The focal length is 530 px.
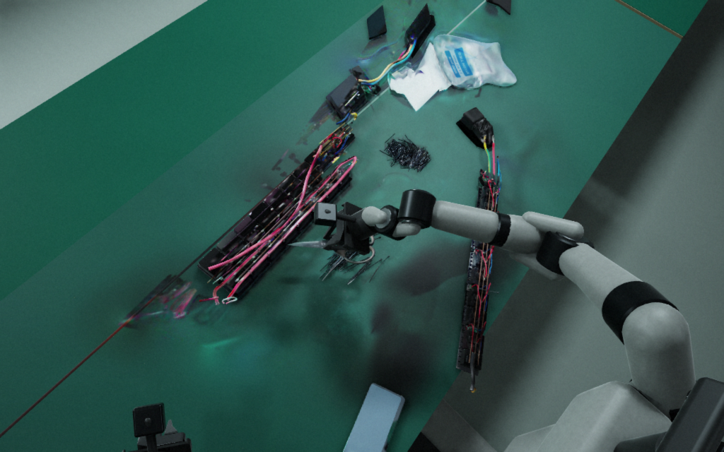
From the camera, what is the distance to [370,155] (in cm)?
137.9

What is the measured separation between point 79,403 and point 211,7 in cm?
112.2

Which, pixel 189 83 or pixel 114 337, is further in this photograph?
pixel 189 83

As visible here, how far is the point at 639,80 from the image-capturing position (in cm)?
167.0

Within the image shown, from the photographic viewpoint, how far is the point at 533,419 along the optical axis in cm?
187.7

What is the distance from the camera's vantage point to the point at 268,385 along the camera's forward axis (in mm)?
1067

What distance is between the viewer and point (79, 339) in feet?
3.466

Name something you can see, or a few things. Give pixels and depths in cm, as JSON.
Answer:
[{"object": "white paper sheet", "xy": [421, 87], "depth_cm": 151.7}, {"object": "mobile phone", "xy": [372, 413], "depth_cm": 106.2}, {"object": "long black strip", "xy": [263, 254], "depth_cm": 118.7}, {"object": "plastic bag", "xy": [465, 56], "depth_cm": 157.6}, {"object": "black wiring assembly", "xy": [480, 265], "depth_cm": 124.0}]

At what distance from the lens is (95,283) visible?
3.654 ft

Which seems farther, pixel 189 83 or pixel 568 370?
pixel 568 370

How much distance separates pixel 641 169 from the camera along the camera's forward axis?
251.7cm

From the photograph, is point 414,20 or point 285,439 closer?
point 285,439

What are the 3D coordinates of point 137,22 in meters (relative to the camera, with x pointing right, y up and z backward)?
(-1.056, 0.960, -2.493)

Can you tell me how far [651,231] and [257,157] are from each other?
6.129 ft

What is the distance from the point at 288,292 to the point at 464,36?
1003mm

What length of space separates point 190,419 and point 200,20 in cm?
109.0

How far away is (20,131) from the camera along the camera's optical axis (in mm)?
1260

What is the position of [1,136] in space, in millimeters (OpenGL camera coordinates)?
(-848, 210, -1246)
